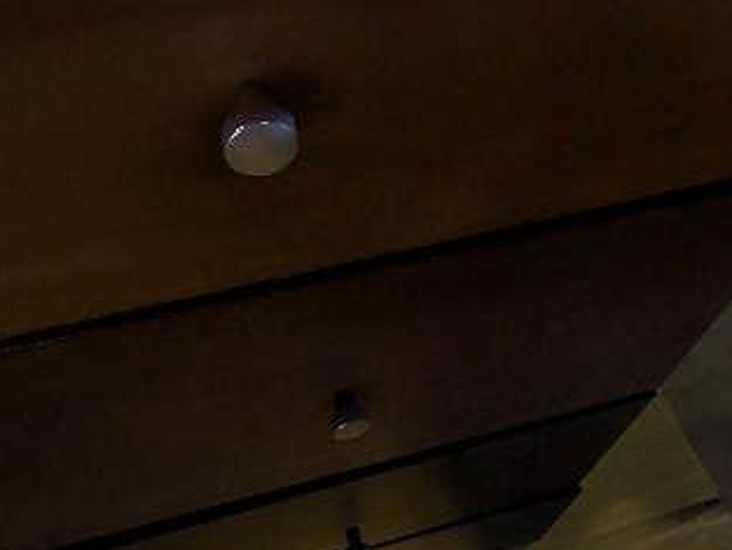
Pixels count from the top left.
### Depth difference? point [258, 197] vs. point [431, 3].
Approximately 3.1 cm.

### Please compute the straight-line distance between point [146, 525] and point [258, 197].
Approximately 23.2 cm.

### How far does point [3, 424] lie from the point of view of this shot?
Approximately 19.8 cm.

### camera to point [146, 525] distance pls
Approximately 31.3 cm.

### If I'm looking through this camera, how far away is point [630, 394]?
Approximately 33.3 cm.

### Pick the farther one: point [485, 106] or point [550, 422].
Point [550, 422].

